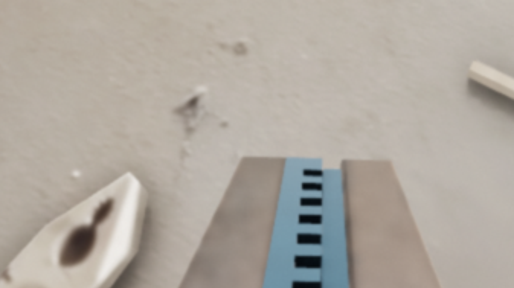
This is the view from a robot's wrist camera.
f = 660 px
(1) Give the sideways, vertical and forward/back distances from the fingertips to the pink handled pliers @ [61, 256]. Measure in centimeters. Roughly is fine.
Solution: left 8, then down 6, then forward 12
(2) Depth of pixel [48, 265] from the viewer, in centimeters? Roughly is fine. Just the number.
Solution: 21
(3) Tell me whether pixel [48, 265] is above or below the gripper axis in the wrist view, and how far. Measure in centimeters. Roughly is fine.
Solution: down 6
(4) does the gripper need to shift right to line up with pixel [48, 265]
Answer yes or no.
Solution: no
